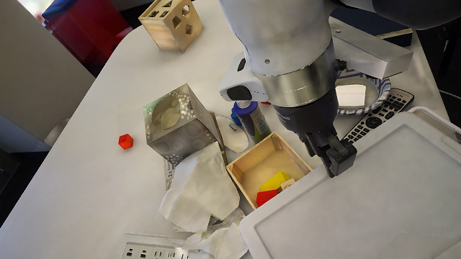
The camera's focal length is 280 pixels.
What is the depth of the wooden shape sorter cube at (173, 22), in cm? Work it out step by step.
True size ≈ 19.7 cm
Edges: (152, 38), (195, 8)
Size in pixels = √((195 - 152)² + (38 - 8)²) = 52 px
Distance = focal length · true size / size in pixels = 280 · 19.7 / 52 = 106.1 cm
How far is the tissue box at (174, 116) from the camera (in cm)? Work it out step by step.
True size ≈ 14.0 cm
Edges: (167, 94), (188, 156)
Size in pixels = √((188 - 167)² + (156 - 94)²) = 65 px
Distance = focal length · true size / size in pixels = 280 · 14.0 / 65 = 60.3 cm
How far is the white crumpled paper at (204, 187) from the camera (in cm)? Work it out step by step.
True size ≈ 15.5 cm
Edges: (163, 215), (227, 173)
Size in pixels = √((227 - 163)² + (215 - 173)²) = 77 px
Distance = focal length · true size / size in pixels = 280 · 15.5 / 77 = 56.4 cm
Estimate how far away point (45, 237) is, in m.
0.751
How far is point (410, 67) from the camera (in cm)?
64.6
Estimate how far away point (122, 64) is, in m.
1.141
